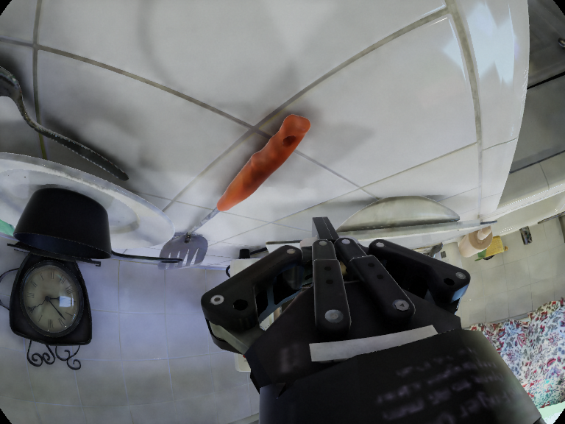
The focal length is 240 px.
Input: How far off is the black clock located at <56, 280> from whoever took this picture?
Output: 26.7 centimetres.
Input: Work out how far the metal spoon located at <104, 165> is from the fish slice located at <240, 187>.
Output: 8.8 centimetres.
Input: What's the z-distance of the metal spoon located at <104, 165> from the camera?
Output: 11.5 centimetres.
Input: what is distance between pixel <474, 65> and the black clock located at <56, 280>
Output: 55.3 centimetres.
